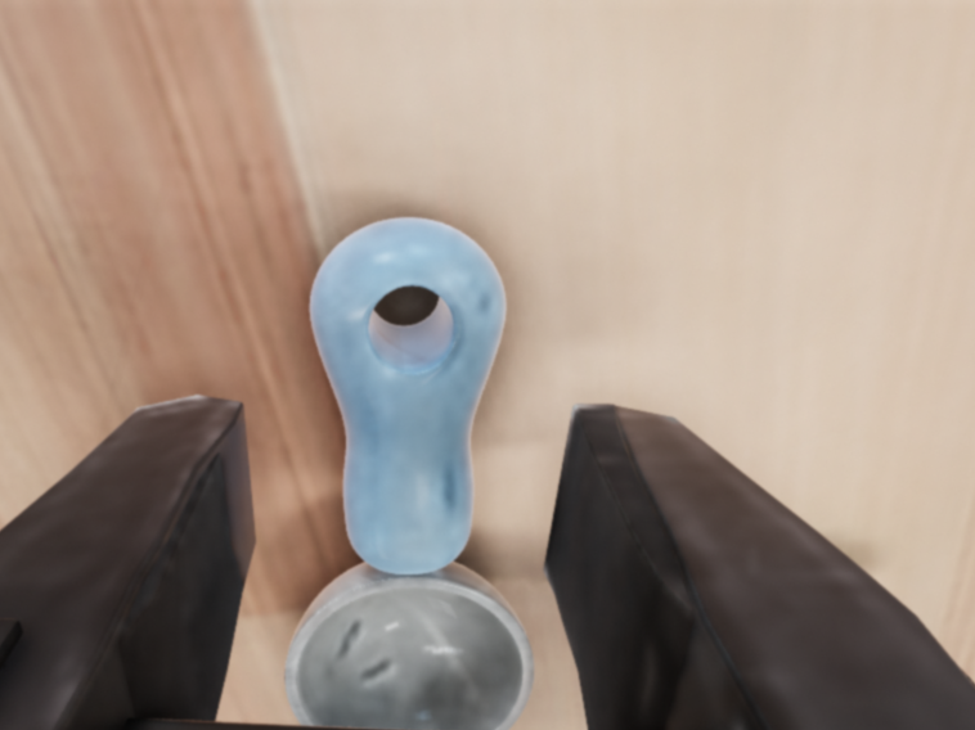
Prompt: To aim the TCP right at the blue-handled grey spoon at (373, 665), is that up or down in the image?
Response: down

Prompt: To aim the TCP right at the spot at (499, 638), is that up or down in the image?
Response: down

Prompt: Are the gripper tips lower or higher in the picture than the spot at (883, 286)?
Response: lower

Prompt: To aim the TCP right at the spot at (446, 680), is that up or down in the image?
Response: down

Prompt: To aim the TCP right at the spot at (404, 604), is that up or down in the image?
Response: down

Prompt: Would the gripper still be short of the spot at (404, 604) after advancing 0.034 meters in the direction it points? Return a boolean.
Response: false

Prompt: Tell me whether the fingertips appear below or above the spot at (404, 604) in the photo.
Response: above

